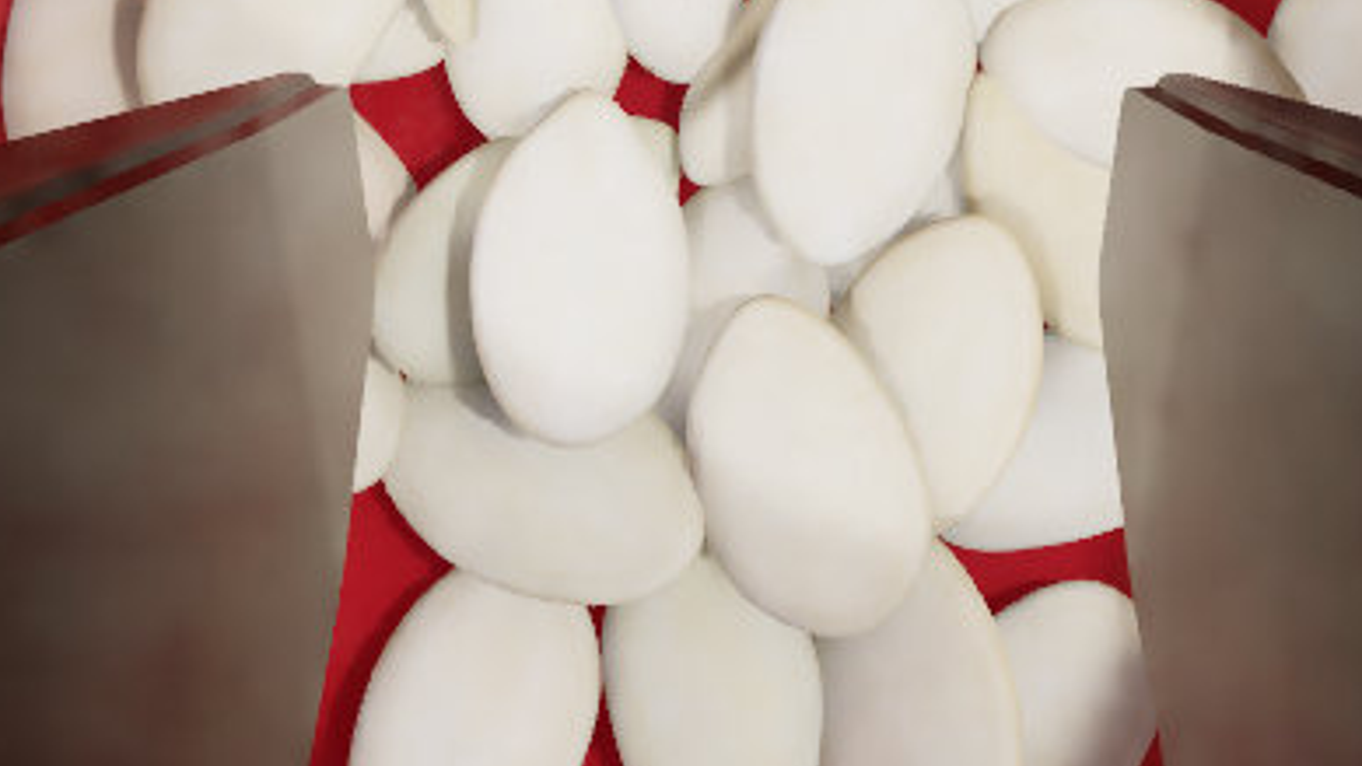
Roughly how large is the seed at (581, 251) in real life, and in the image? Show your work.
Actual size ≈ 2.0 cm
Edge pixels: (581, 87), (581, 447)
Size in the image = 447 − 87 = 360 px
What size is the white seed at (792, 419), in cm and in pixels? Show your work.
Actual size ≈ 1.9 cm
Edge pixels: (759, 294), (850, 636)
Size in the image = √((850 − 759)² + (636 − 294)²) = 354 px
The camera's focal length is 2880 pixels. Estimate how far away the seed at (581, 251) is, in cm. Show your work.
Depth = focal length × actual size / size in the image = 2880 × 2.0 / 360 = 16.0 cm
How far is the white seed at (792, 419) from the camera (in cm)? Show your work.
Depth = focal length × actual size / size in the image = 2880 × 1.9 / 354 = 15.5 cm
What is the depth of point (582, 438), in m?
0.157
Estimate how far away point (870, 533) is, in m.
0.156
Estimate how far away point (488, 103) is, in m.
0.161
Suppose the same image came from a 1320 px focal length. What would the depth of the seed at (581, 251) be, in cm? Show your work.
Depth = focal length × actual size / size in the image = 1320 × 2.0 / 360 = 7.3 cm
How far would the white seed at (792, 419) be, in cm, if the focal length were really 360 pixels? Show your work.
Depth = focal length × actual size / size in the image = 360 × 1.9 / 354 = 1.9 cm
